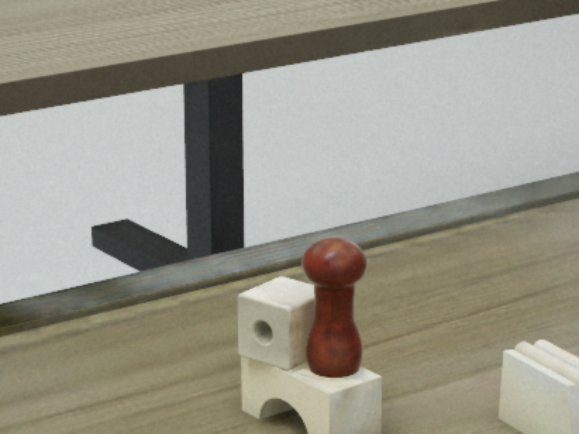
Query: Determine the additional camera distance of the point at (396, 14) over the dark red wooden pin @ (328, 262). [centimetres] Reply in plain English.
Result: 21.9 cm farther.
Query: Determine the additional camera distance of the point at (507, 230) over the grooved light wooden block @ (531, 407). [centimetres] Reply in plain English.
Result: 27.1 cm farther.
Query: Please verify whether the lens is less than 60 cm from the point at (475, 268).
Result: Nope.
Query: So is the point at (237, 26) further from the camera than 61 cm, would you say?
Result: Yep.
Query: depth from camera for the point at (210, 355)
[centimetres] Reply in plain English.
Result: I'd say 94.9 cm.
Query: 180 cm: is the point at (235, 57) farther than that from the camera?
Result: Nope.
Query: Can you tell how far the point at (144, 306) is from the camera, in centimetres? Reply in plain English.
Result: Close to 101.2 cm.
